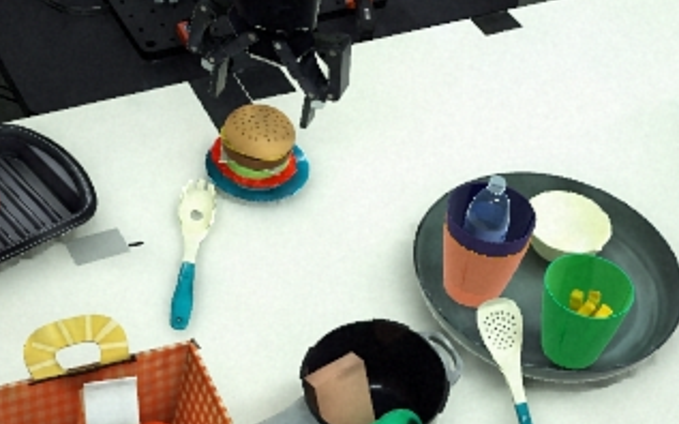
<question>Identify the one closer to the camera: pixel column 185, row 3 or the dark grey pot @ column 390, row 356.</question>
<answer>The dark grey pot @ column 390, row 356.</answer>
<question>i need the depth for the green plastic cup @ column 566, row 339
Use m.</question>
<answer>Approximately 1.36 m.</answer>
<question>What distance is the toy burger @ column 262, row 148 from the camera at (m)?</question>
<answer>Approximately 1.48 m.</answer>
